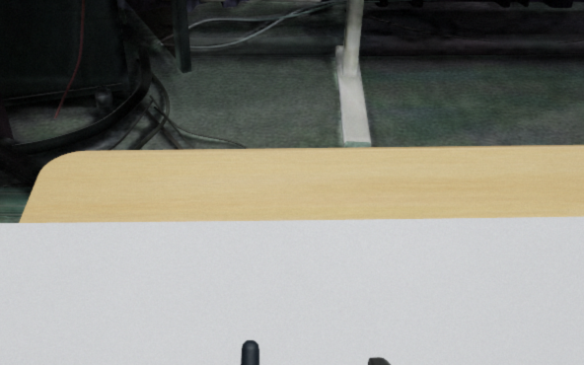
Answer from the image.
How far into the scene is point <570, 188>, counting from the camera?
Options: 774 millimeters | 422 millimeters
422 millimeters
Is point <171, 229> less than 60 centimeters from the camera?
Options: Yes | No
Yes
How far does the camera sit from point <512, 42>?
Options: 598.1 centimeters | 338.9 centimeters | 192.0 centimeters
192.0 centimeters
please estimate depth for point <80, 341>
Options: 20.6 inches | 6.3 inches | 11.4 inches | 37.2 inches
11.4 inches
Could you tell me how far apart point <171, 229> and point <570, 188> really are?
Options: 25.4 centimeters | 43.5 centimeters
25.4 centimeters
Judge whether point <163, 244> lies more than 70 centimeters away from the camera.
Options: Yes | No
No
